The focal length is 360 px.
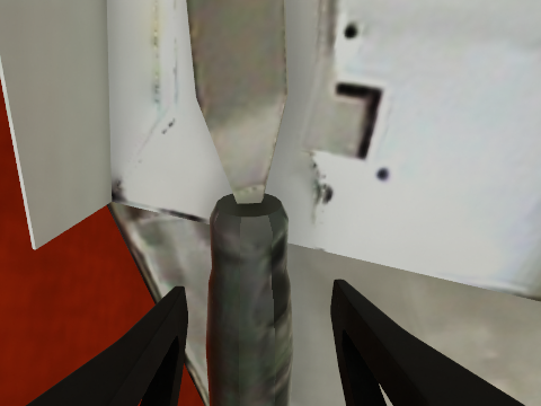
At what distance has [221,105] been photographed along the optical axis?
0.107 meters

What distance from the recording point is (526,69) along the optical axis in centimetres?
10.7

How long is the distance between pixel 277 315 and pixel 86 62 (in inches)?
4.07

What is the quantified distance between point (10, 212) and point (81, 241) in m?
0.044

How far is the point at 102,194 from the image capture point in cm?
13.8

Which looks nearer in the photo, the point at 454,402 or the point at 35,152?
the point at 454,402

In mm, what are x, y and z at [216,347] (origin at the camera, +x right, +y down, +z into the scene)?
(-19, 52, 129)

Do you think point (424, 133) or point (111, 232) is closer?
point (424, 133)

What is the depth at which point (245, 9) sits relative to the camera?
3.85 inches

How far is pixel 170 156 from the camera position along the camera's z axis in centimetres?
13.7

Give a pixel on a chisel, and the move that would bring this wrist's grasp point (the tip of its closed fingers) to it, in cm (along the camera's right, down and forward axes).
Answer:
[221,67], offset (-1.0, -6.9, -1.2)

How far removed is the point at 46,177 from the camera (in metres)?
0.098

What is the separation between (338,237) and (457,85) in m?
0.063

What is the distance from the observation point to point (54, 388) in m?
0.061

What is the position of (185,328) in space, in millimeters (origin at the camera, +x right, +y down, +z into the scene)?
(-27, 39, 112)

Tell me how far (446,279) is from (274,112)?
89 millimetres

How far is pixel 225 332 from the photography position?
0.124 metres

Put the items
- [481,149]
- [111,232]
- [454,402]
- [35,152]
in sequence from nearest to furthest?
[454,402] → [35,152] → [481,149] → [111,232]
